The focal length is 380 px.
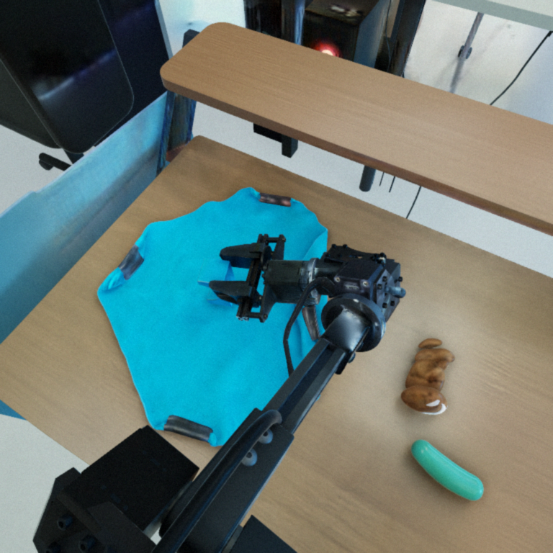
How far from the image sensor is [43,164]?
1.514 meters

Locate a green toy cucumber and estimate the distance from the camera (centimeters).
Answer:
(451,479), 35.3 centimeters

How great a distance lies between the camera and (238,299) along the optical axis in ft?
1.237

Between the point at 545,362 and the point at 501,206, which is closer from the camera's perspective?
the point at 501,206

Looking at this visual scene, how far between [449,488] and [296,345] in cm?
20.1

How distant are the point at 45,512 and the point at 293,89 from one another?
1.510 ft

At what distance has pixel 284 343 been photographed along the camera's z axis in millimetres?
301

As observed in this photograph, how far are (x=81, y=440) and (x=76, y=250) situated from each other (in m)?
0.296

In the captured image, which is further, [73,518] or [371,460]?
[371,460]

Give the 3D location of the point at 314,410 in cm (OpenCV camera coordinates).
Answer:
(4.1, 14.4, 40.8)

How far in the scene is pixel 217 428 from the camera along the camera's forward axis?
1.287 ft

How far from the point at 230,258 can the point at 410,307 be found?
0.745ft

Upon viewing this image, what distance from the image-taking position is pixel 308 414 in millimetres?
406

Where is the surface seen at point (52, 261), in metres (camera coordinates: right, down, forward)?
(-0.322, -0.022, 0.546)

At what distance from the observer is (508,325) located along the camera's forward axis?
17.79 inches

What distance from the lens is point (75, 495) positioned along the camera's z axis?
143 mm

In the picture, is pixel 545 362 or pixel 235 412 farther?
pixel 545 362

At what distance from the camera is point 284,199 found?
53.8 centimetres
